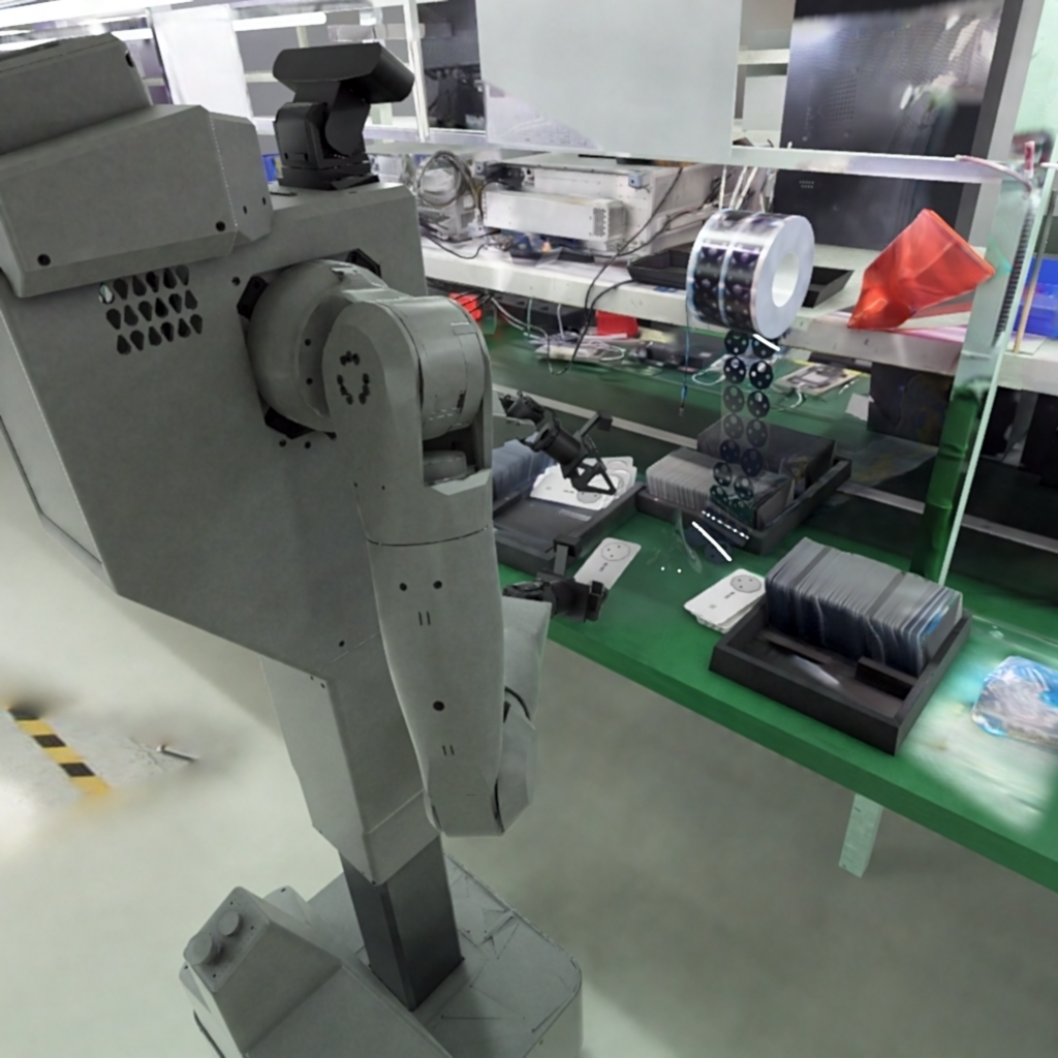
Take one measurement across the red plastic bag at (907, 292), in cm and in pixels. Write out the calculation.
Actual size ≈ 18.8 cm
Edges: (872, 329), (961, 238)
Size in pixels = sqrt((961 - 872)^2 + (329 - 238)^2) = 127 px
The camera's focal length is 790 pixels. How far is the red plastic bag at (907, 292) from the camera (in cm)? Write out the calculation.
Depth = focal length * actual size / size in pixels = 790 * 18.8 / 127 = 116.9 cm
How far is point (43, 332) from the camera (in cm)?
57.9
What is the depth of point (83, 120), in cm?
57.9
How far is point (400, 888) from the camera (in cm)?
118.8
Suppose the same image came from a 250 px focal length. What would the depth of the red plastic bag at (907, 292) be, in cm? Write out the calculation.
Depth = focal length * actual size / size in pixels = 250 * 18.8 / 127 = 37.0 cm
